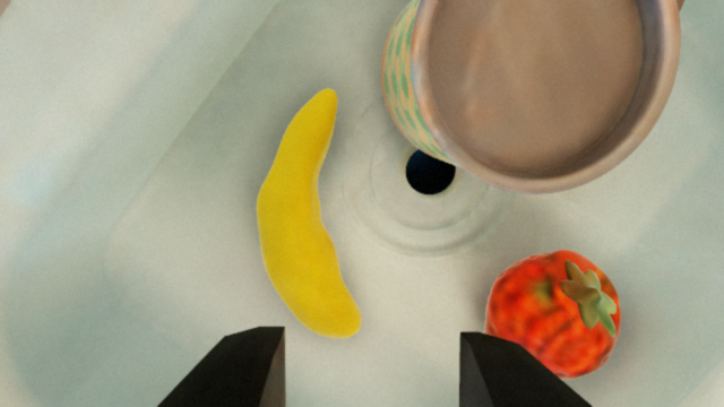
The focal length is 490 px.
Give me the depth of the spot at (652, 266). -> ~17.0 cm
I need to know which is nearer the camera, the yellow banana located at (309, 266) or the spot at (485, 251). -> the yellow banana located at (309, 266)
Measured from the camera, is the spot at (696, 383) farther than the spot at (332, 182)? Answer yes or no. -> no
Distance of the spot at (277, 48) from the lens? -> ~16.1 cm
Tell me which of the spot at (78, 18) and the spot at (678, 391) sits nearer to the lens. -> the spot at (78, 18)
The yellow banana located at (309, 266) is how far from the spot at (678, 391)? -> ~11.0 cm
